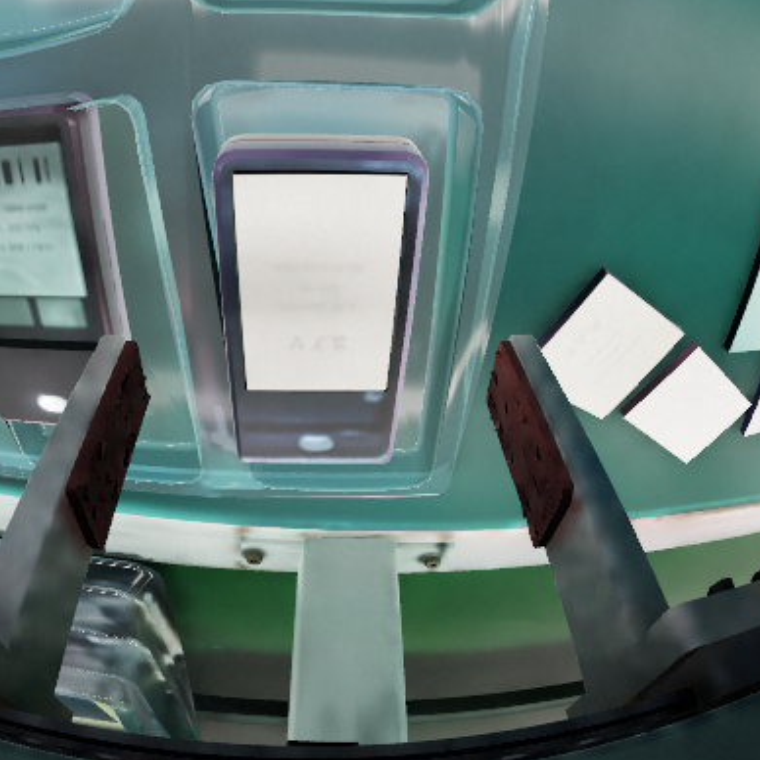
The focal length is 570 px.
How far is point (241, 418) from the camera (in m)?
0.174
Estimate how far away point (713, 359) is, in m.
0.191
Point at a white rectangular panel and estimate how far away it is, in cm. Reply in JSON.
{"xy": [335, 320], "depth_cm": 15.5}
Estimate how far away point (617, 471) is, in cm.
22.4
